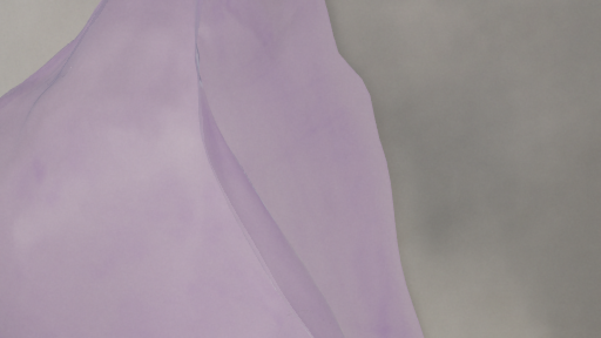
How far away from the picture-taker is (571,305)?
0.12 meters

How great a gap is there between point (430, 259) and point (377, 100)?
0.166ft

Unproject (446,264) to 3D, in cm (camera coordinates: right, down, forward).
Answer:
(4.1, 2.7, 14.4)

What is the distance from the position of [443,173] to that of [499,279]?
32 millimetres

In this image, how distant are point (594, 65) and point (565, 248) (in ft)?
0.14

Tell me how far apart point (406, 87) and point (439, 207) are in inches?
1.44

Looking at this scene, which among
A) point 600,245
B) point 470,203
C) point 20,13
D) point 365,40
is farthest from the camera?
point 20,13

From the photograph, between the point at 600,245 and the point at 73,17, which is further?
the point at 73,17

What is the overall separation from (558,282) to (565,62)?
5.4 cm

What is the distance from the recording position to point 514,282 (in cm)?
13.2

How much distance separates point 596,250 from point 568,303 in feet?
0.05

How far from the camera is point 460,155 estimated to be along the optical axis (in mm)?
142

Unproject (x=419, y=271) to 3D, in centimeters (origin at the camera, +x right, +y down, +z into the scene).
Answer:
(3.5, 3.0, 15.0)

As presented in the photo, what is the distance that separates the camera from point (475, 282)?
0.455 ft

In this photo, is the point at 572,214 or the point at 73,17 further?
the point at 73,17

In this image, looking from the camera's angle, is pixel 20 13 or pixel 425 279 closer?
pixel 425 279

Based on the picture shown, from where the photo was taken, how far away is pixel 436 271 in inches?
5.76

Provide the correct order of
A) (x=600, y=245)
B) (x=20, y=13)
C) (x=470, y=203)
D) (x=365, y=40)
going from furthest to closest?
(x=20, y=13), (x=365, y=40), (x=470, y=203), (x=600, y=245)

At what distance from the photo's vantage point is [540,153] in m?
0.13

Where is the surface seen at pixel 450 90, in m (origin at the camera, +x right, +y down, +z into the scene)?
(0.042, -0.022, 0.144)

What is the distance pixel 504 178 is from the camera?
0.13 meters

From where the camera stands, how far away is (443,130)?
145mm

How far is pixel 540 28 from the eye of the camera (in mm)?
129
